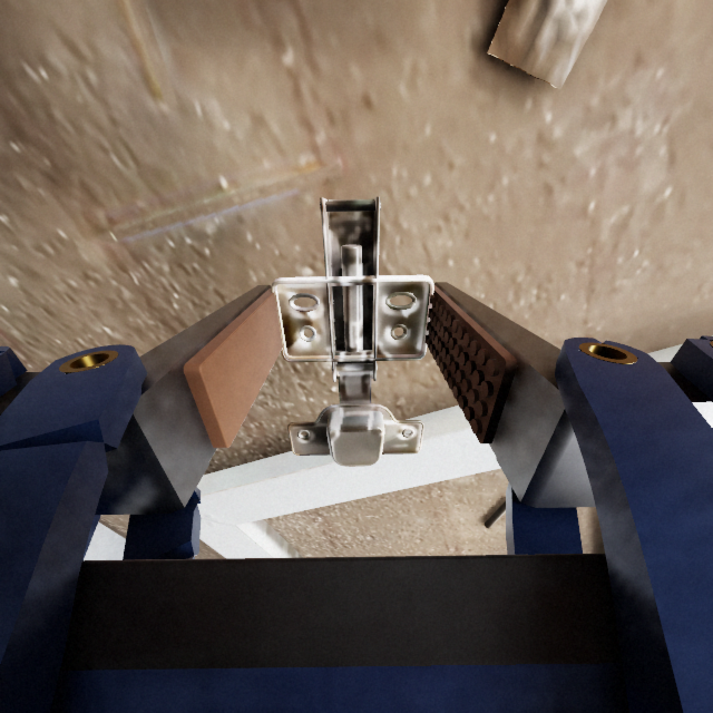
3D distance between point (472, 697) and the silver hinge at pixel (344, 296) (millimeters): 86
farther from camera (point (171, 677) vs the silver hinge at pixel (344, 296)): silver hinge at pixel (344, 296)
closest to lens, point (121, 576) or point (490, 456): point (121, 576)
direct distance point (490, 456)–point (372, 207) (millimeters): 166
